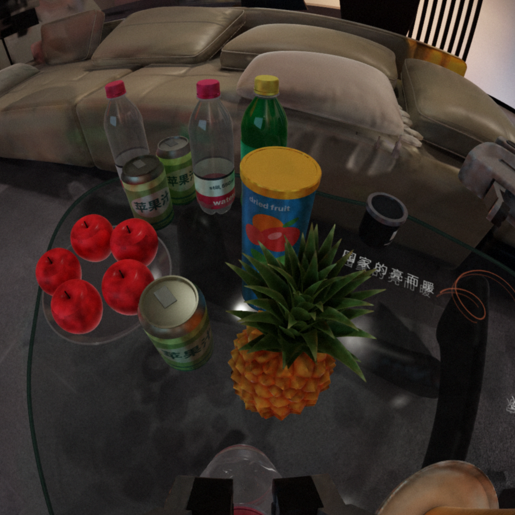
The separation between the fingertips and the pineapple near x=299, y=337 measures 13.7 cm.
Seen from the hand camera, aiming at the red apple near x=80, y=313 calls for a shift up.
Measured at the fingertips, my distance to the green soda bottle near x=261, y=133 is 36.9 cm.
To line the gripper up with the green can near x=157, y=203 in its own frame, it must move 20.7 cm up.
